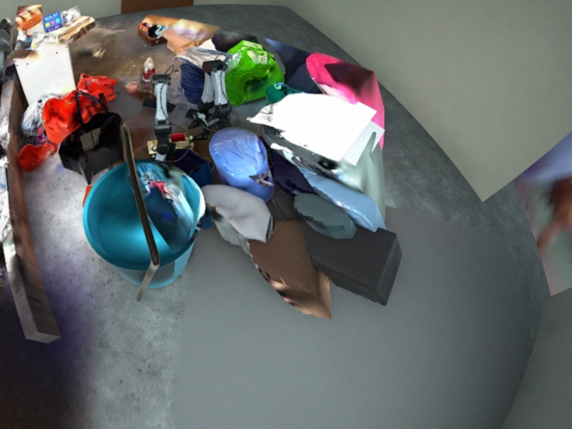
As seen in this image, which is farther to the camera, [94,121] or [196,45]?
[196,45]

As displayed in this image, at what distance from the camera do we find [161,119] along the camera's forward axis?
3.996ft

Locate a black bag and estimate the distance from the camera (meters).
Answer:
(108, 140), 1.220 meters

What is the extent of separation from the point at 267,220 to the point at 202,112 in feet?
2.739

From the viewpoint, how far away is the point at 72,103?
1.106 meters

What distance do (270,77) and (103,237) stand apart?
149.5cm

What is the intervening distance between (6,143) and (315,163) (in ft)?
5.296

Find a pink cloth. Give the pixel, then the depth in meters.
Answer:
[335, 77], 1.423 meters

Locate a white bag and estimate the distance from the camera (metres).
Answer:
[236, 211], 1.174 metres

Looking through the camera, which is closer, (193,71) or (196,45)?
(193,71)

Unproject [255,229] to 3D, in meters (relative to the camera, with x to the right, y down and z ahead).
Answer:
(-0.123, 0.062, 1.155)

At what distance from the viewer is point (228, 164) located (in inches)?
44.97

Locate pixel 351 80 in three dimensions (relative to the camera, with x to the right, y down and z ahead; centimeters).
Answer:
(37.9, -77.2, 147.9)

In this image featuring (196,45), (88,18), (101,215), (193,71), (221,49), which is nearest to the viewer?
(101,215)

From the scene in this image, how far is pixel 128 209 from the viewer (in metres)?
0.984

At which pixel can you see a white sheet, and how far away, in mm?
(315, 130), 1232 mm

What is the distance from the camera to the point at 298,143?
45.52 inches

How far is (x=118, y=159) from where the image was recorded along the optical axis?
1.356 meters

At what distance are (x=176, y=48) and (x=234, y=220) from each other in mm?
1721

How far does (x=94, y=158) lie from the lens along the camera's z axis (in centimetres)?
120.1

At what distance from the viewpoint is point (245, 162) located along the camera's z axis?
117.4 cm
